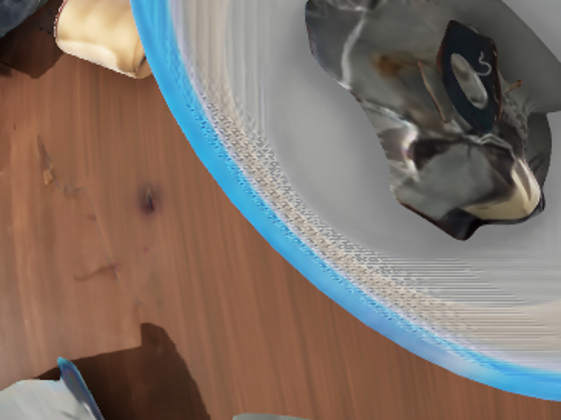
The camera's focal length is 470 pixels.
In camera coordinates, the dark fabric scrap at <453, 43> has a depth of 17.2 centimeters.
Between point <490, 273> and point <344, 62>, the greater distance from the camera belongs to point <344, 62>.
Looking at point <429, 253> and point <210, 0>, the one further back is point <429, 253>.
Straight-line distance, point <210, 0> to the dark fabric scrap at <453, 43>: 10.8 centimeters.
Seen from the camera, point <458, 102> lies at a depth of 16.8 centimeters.
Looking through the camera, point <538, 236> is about 16.4 centimeters away.
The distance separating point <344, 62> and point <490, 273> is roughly 10.3 centimeters.
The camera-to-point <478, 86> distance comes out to 16.7 centimeters.
